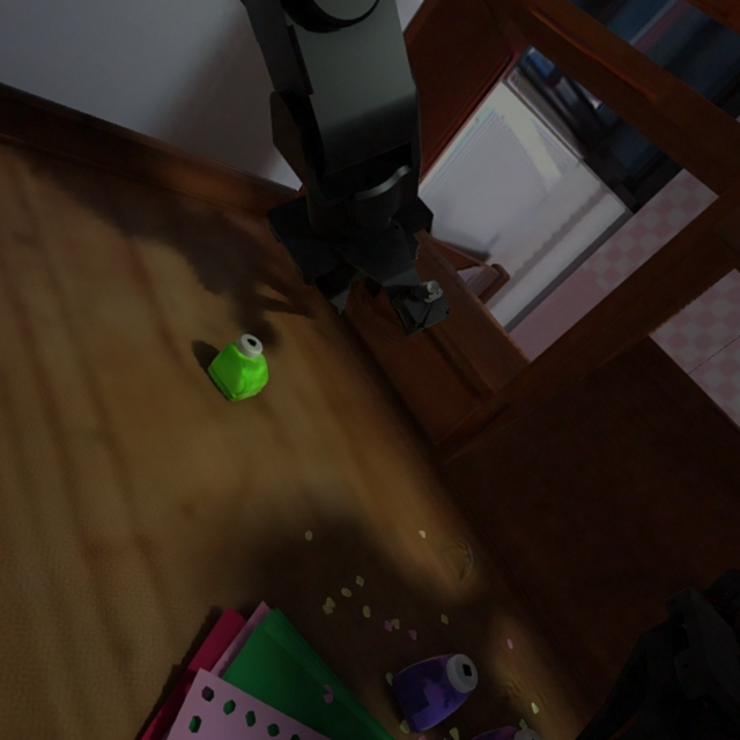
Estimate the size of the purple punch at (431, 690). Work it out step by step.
Real size ≈ 4.0 cm
Edges: (400, 706), (476, 668)
Size in the image = √((476 − 400)² + (706 − 668)²) = 85 px
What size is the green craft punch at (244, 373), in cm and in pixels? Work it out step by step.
Real size ≈ 3.6 cm
Edges: (226, 345), (257, 392)
Size in the image = √((257 − 226)² + (392 − 345)²) = 56 px
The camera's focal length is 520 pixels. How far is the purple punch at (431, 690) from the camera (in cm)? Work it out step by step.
Distance = focal length × real size ÷ size in the image = 520 × 4.0 ÷ 85 = 24.5 cm
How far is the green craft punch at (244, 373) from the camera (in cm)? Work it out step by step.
Distance = focal length × real size ÷ size in the image = 520 × 3.6 ÷ 56 = 33.4 cm
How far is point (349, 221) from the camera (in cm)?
32.9
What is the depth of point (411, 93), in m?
0.275
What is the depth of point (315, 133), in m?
0.270
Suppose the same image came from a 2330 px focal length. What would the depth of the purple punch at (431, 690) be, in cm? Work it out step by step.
Distance = focal length × real size ÷ size in the image = 2330 × 4.0 ÷ 85 = 109.6 cm
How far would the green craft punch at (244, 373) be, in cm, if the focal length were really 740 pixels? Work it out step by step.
Distance = focal length × real size ÷ size in the image = 740 × 3.6 ÷ 56 = 47.6 cm
